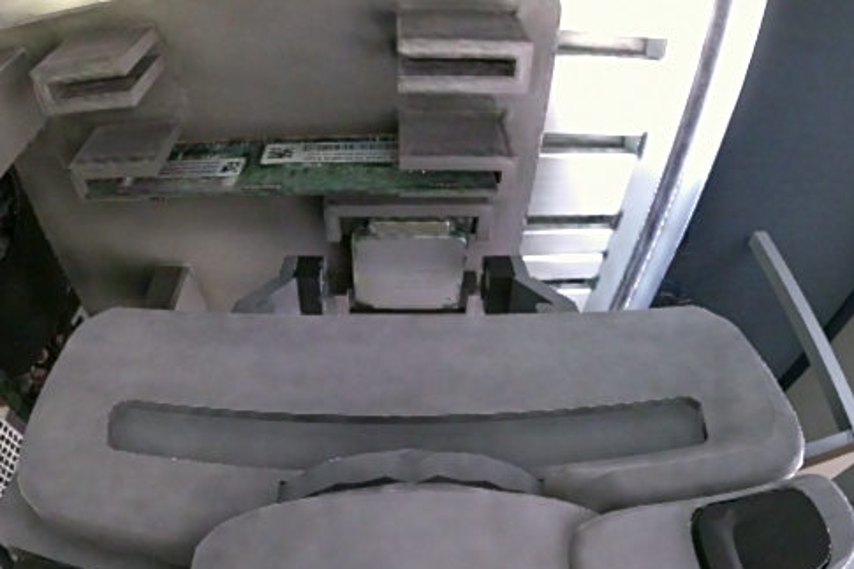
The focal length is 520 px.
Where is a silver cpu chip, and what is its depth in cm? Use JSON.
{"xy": [421, 258], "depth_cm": 19.1}
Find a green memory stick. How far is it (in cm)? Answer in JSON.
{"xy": [335, 169], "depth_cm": 15.8}
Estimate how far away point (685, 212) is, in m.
0.205
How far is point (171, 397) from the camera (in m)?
0.113
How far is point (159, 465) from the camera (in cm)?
9.5
